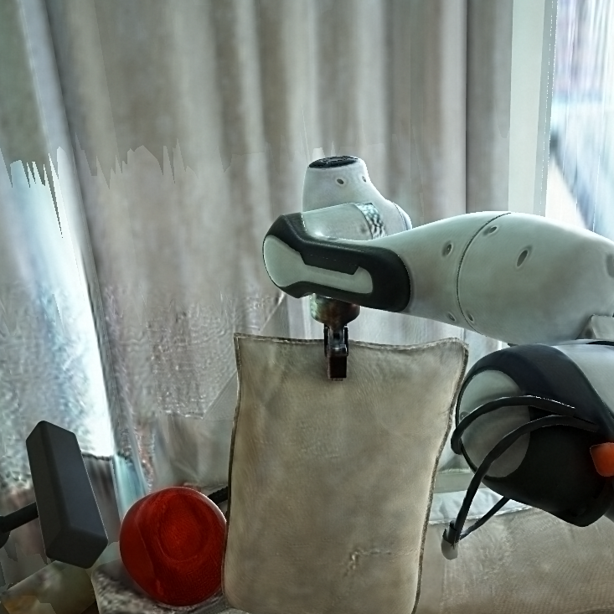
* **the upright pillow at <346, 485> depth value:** 39 in.
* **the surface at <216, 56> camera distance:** 47 in.
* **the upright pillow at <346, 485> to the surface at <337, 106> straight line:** 28 in.
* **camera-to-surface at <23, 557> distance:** 60 in.
